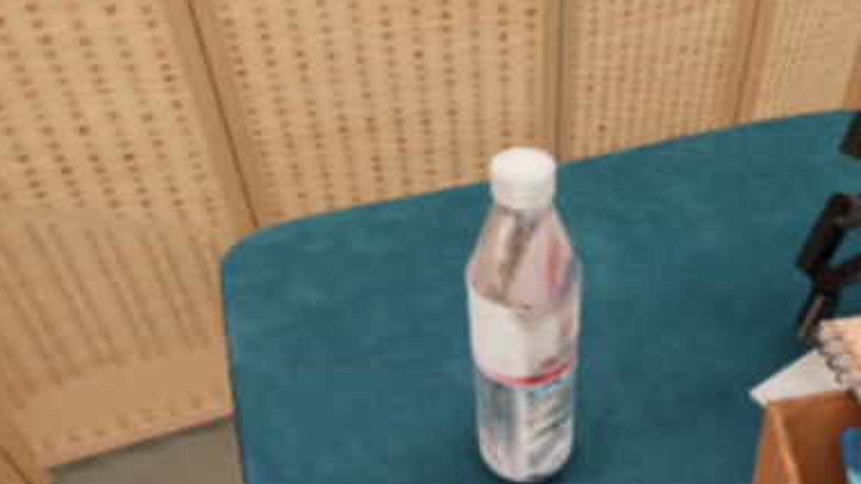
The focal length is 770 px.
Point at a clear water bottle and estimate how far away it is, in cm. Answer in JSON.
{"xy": [510, 251], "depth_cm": 37.8}
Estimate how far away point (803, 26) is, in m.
1.443
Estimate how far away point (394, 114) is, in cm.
118.9
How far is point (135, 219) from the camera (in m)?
1.142
